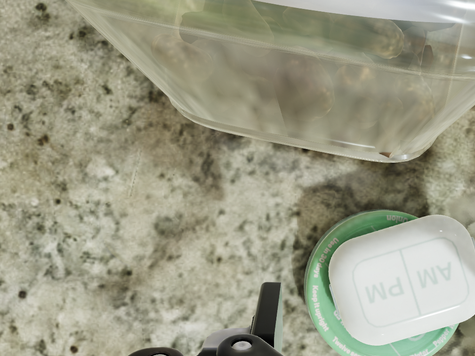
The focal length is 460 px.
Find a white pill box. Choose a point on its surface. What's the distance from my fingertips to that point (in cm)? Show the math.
Where the fingertips would meet: at (402, 294), depth ~ 16.8 cm
White pill box: at (436, 288), depth ~ 18.0 cm
Forward = object depth - fingertip depth = 18.0 - 16.8 = 1.2 cm
Right of the fingertips ~ 1.6 cm
Down from the fingertips ~ 0.0 cm
Total distance = sqrt(forward**2 + right**2 + down**2) = sqrt(1.2**2 + 1.6**2 + 0.0**2) = 2.0 cm
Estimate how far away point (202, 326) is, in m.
0.22
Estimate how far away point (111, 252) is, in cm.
22.4
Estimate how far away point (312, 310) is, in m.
0.20
